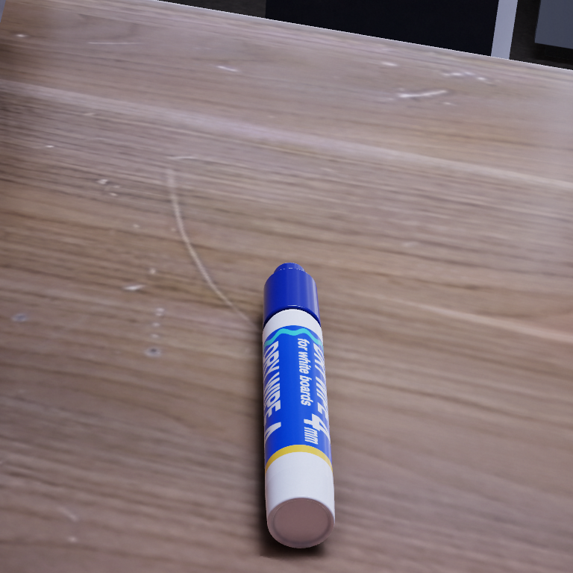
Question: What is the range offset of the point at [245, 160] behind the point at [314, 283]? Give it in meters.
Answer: around 0.100 m

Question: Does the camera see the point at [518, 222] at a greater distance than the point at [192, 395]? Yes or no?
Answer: yes

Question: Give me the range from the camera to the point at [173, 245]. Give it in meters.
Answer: around 0.546 m

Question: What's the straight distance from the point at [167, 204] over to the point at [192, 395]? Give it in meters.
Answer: around 0.117 m

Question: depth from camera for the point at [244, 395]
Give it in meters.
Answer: around 0.473 m

